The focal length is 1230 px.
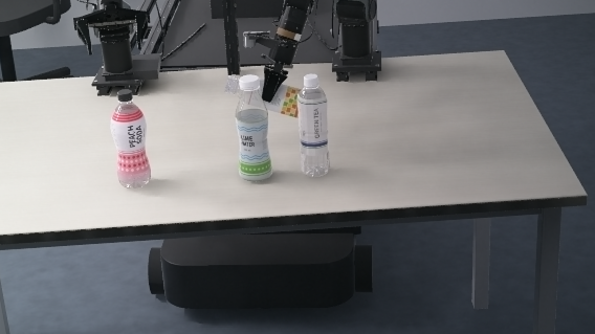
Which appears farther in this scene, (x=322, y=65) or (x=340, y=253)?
(x=340, y=253)

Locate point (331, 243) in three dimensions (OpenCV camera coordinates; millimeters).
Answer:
(96, 216, 3473)

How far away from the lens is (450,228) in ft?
12.835

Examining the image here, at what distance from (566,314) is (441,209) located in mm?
1111

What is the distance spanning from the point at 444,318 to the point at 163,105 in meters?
1.040

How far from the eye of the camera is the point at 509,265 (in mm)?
3695

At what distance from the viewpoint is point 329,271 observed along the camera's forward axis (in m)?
3.389

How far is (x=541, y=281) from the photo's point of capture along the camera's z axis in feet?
8.600

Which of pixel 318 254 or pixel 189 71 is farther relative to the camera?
pixel 318 254

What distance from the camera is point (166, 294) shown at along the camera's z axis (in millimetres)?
3507

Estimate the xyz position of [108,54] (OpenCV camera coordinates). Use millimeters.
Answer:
(-468, -278, 3044)

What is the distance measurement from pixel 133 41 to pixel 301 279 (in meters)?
0.806

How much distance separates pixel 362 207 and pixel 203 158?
0.429 meters

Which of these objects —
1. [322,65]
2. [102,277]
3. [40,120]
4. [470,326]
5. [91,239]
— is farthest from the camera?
[102,277]

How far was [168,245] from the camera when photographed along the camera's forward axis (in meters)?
3.506

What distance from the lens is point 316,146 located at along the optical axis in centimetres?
257.8

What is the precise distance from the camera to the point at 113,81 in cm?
307.2
